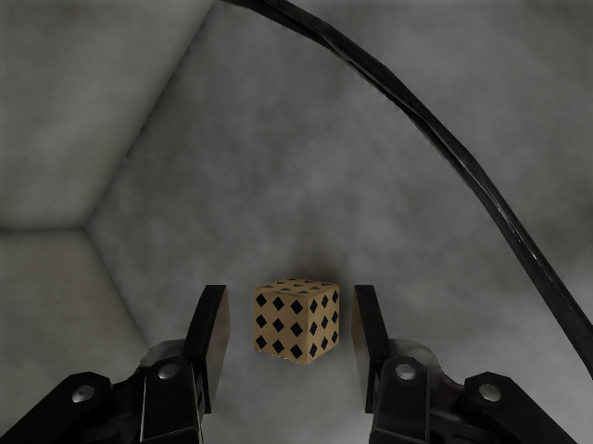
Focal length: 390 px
Operator: Depth check: is point (388,314) in front of point (104,426) from the camera's point of view? Return a boolean.
Robot: false
Operator: Depth check: is point (89,136) in front of point (431,170) from the camera's point of view? Return a boolean.
Robot: false
Operator: Depth check: is the patterned cube at (296,331) in front of point (148,252) from the camera's point of view? Return a boolean.
Robot: true
Operator: Work out how far point (489,302) is from the camera's viewpoint. In cm, please.
Robot: ~14.9 cm
Operator: Checking: how far is point (478,73) from my camera right now, in cm?
Robot: ~14.8 cm
